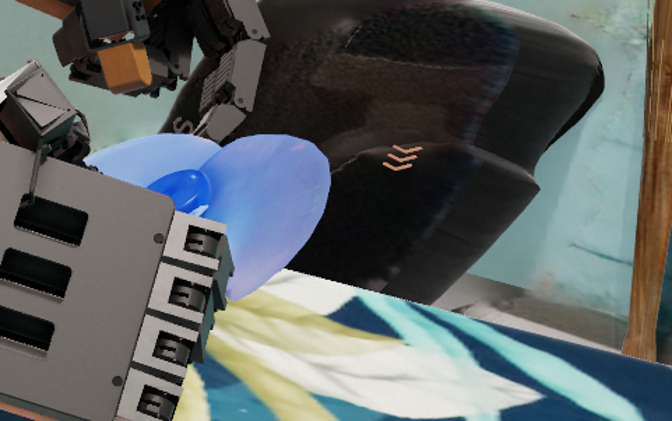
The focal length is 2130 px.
> What distance is the point at (53, 100) from the camera at?
1.07 m
> From where this photo was taken, how far away is the twig broom near (664, 76)?
2.43 m
> Which lies at a shorter distance from the camera: the point at (102, 344) or the point at (634, 312)?
the point at (102, 344)
> If I'm looking through this camera, how far away is the point at (204, 126)?
1.35 m
> Can you tell how far the point at (507, 105) is from the camera?
2.33 m
> In this picture, how far from the camera is the point at (345, 143)?
2.27 m
> depth from camera for the point at (428, 45)
2.22 m
